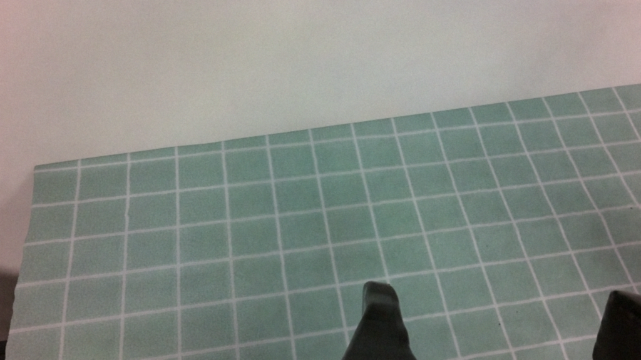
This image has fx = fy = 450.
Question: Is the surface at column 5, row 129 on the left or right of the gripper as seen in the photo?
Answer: left

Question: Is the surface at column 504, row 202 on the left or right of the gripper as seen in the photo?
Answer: right

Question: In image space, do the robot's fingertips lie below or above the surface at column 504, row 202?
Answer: below

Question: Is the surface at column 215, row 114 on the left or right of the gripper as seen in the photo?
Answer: left

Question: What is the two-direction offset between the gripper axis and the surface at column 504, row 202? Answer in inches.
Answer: 6.0 inches to the right, then 3.2 inches down

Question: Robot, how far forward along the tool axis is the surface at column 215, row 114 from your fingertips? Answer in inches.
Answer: 13.5 inches

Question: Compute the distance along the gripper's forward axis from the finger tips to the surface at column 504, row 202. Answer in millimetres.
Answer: 343 millimetres

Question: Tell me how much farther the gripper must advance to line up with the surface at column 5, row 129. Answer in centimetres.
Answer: 29.9 centimetres

